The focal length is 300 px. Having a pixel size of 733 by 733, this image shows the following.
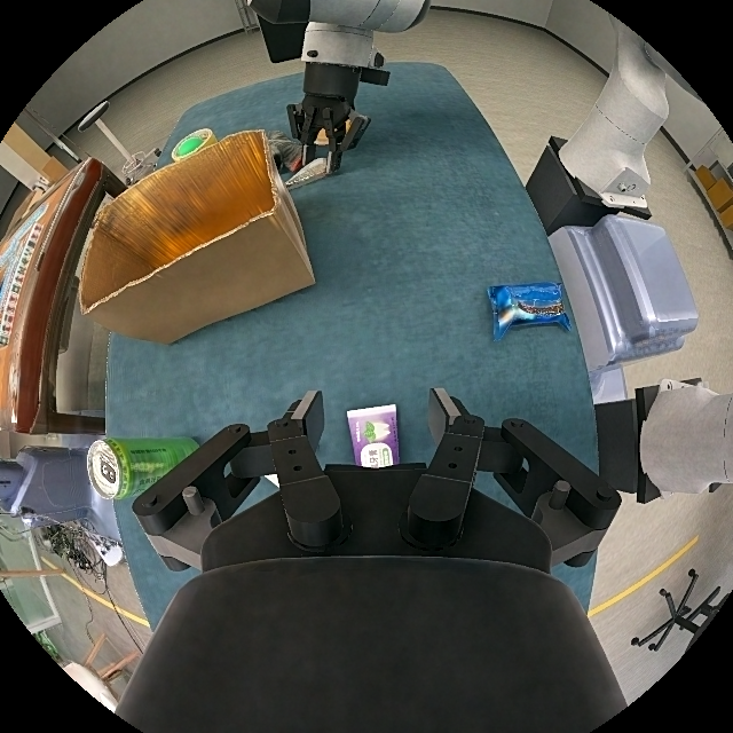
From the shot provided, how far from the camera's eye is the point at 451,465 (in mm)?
74

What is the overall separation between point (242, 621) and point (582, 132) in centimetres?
63.6

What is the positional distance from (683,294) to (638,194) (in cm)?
21.6

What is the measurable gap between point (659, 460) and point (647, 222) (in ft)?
1.397

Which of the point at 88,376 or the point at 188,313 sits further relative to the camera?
the point at 88,376

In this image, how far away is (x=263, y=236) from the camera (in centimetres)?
22.1

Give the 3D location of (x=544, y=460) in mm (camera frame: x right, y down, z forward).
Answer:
(55, 29, 77)

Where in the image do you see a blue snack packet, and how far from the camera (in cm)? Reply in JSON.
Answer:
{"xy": [507, 302], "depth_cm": 29.7}

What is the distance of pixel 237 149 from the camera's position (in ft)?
0.761

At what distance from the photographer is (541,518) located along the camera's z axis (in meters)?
0.065

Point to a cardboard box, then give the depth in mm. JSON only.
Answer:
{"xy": [244, 227], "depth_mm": 198}

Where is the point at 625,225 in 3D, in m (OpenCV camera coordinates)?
(0.437, -0.238, 0.320)

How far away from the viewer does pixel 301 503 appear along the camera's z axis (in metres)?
0.058

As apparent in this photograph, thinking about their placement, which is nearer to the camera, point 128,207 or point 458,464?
point 458,464

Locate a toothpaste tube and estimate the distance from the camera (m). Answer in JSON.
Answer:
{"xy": [372, 443], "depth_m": 0.294}

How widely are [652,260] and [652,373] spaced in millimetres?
1217

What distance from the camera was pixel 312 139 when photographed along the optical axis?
351 mm

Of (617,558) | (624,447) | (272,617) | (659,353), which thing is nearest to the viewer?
(272,617)

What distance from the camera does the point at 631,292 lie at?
322 millimetres

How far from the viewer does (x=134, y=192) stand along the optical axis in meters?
0.216
